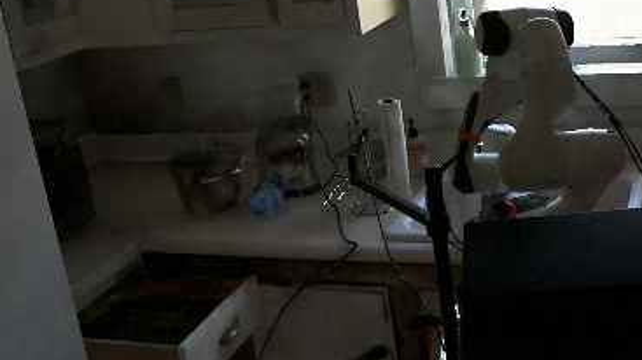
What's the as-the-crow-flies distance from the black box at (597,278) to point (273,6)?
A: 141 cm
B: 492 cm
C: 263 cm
A

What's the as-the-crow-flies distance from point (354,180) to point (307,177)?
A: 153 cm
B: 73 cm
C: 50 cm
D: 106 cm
B

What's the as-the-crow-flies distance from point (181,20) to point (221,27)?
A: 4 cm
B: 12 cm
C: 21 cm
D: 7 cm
B

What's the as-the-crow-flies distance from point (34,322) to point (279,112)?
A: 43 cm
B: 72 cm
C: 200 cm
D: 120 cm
D

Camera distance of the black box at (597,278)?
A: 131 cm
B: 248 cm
A

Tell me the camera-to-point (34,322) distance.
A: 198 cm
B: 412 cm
A

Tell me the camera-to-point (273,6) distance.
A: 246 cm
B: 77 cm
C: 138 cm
A

